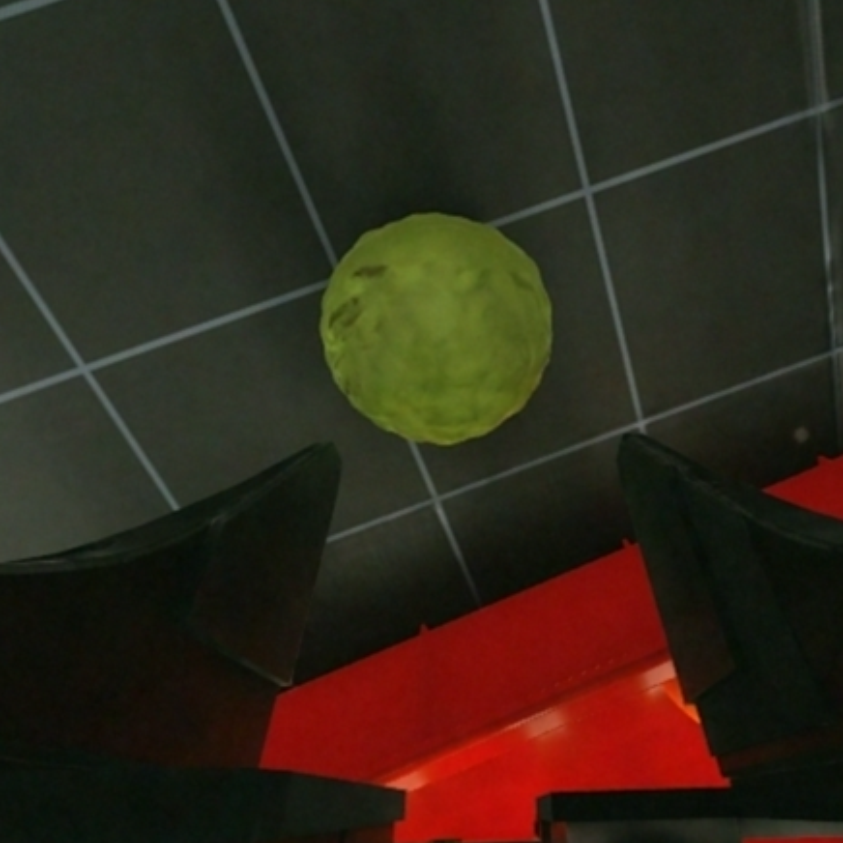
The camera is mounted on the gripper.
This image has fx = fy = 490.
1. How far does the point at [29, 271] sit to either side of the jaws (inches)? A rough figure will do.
About 6 inches to the left.
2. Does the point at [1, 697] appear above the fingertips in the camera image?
Nope.
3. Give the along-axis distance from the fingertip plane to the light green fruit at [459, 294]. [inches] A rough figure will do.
Looks like 1 inch.
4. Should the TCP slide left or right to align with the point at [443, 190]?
Pretty sure it's left.
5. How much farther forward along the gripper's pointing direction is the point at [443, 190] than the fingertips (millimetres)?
98 millimetres.
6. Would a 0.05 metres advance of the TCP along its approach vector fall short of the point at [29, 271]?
yep
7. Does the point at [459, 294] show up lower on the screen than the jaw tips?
Nope.
